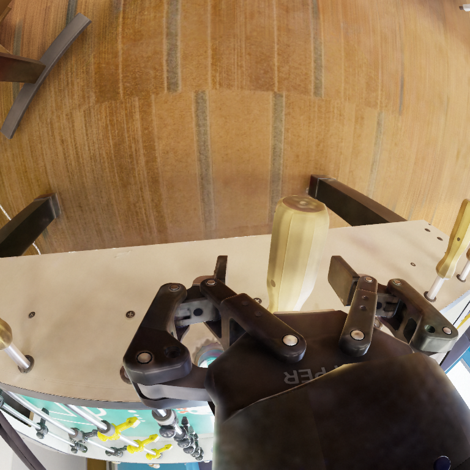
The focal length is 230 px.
Straight-line distance, gripper fingertips to the point at column 112, row 343?

~212 millimetres

Could you work out how far sideways the hand must move to line up with the point at column 10, row 290?

431 millimetres left

Fingertips to the point at column 262, row 278: how far?

~174 millimetres

How much does the wrist need to advance for the fingertips to be even with the point at column 10, row 290?

~54 millimetres

